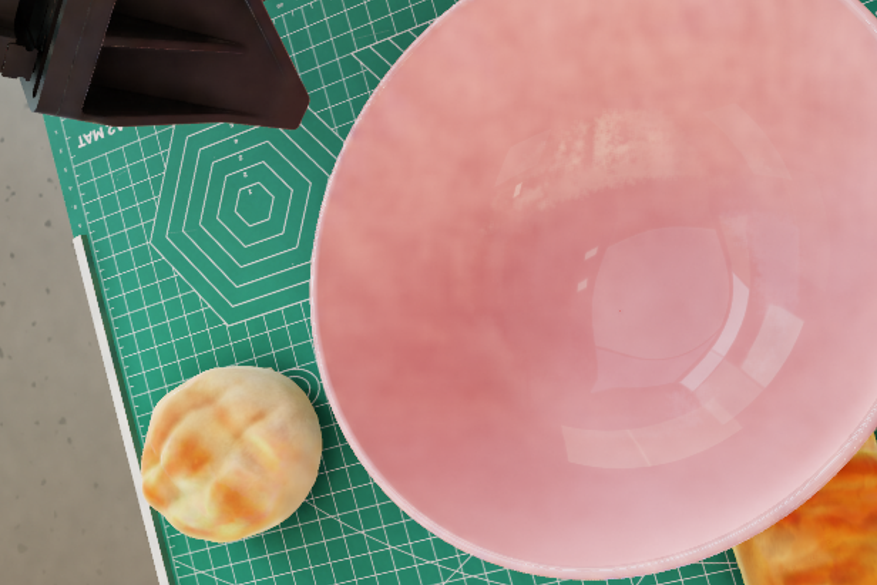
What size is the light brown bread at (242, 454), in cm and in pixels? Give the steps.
Real size: about 7.7 cm
Opposite edges: (142, 454), (321, 454)
Size in pixels = 321 - 142 = 179 px
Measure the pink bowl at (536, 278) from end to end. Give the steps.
Real size: about 20.1 cm
Opposite edges: (387, 495), (871, 11)
Size in pixels = sqrt((871 - 387)^2 + (495 - 11)^2) = 684 px
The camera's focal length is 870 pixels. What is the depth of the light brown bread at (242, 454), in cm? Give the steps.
Distance = focal length * real size / size in pixels = 870 * 7.7 / 179 = 37.4 cm
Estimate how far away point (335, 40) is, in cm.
39.9
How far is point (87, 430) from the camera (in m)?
1.290
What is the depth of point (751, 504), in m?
0.255
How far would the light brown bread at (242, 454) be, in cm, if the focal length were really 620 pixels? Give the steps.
Distance = focal length * real size / size in pixels = 620 * 7.7 / 179 = 26.7 cm
